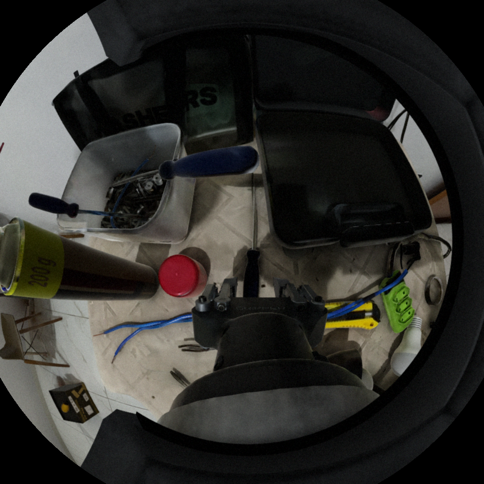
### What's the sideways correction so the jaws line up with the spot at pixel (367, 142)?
252 millimeters to the right.

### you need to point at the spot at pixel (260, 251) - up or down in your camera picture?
Up.

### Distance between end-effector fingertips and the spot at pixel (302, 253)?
Around 80 millimeters.

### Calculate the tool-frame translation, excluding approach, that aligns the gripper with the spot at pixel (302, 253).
68 millimeters to the right, 26 millimeters up.

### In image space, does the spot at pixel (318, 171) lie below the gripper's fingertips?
No.

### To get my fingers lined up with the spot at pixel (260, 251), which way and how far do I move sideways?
9 millimeters to the right.

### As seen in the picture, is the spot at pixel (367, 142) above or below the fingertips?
Above.

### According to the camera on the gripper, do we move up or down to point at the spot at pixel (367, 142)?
Up.

